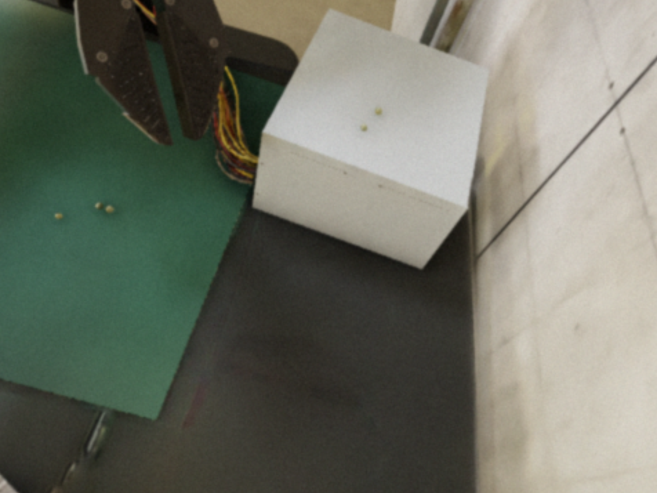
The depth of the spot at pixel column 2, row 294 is 294 mm.
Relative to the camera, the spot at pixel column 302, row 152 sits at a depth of 304 mm.
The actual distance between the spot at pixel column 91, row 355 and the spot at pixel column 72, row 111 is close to 195 mm.
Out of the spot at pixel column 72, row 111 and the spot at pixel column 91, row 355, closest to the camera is the spot at pixel column 91, row 355.
